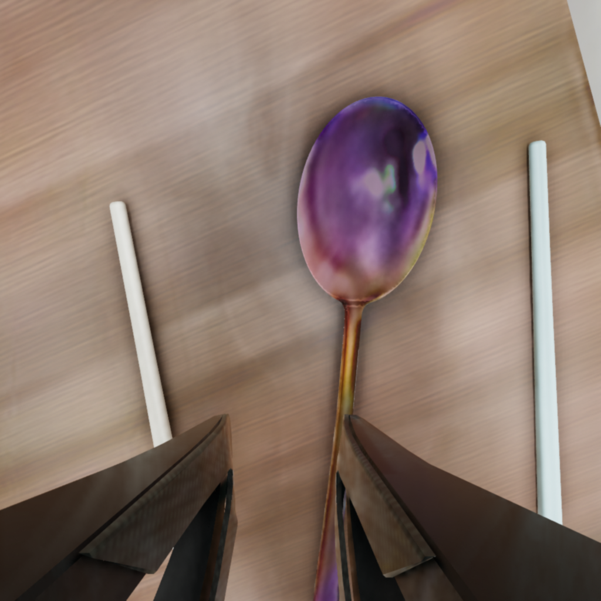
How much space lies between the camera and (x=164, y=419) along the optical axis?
0.477 ft

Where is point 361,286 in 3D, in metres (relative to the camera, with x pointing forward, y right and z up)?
(0.139, 0.019, 0.004)

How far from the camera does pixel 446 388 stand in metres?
0.15

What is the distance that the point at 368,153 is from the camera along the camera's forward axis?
12.5 centimetres

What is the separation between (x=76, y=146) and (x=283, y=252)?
0.07 metres

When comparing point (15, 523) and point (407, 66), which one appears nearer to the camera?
point (15, 523)

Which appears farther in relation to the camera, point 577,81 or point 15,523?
point 577,81

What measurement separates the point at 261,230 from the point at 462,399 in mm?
87

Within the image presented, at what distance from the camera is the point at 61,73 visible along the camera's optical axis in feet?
0.42

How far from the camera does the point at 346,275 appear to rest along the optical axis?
139 mm

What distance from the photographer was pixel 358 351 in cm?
14.6

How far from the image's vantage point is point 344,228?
136 millimetres

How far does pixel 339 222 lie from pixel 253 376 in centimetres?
5.7

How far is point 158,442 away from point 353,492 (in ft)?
0.32

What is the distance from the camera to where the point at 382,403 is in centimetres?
15.0

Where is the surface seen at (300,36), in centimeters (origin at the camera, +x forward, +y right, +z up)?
(12.7, 0.0, 7.5)

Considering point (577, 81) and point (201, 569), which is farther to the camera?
point (577, 81)
